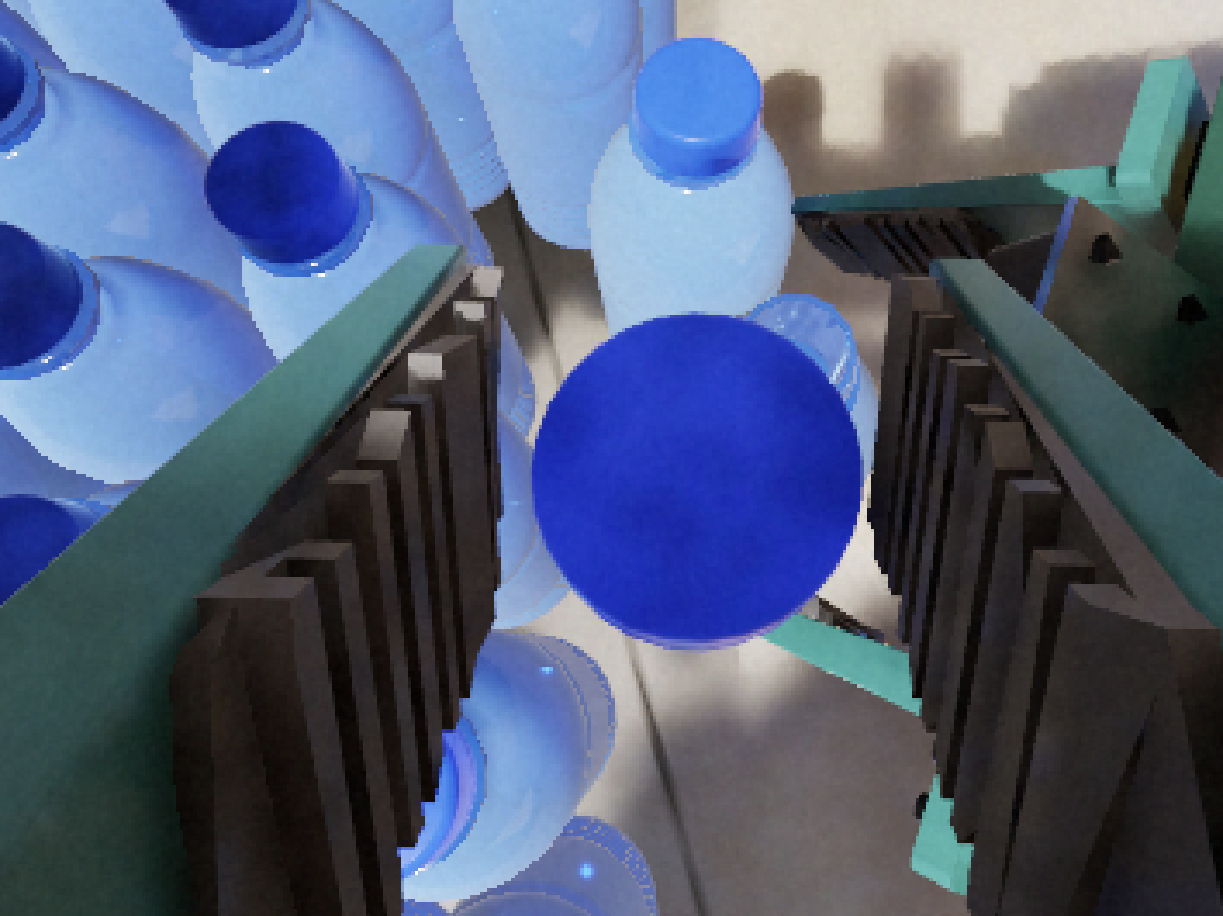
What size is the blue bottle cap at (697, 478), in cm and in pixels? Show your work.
Real span ≈ 2.8 cm
Edges: (578, 597), (815, 361)
Span in the image = √((815 − 578)² + (597 − 361)²) = 334 px
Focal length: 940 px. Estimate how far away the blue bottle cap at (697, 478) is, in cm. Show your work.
Depth = focal length × real span ÷ span in the image = 940 × 2.8 ÷ 334 = 7.9 cm
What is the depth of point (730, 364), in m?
0.080
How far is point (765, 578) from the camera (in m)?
0.074
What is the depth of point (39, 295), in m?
0.186
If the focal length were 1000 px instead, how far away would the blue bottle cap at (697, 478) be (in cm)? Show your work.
Depth = focal length × real span ÷ span in the image = 1000 × 2.8 ÷ 334 = 8.4 cm
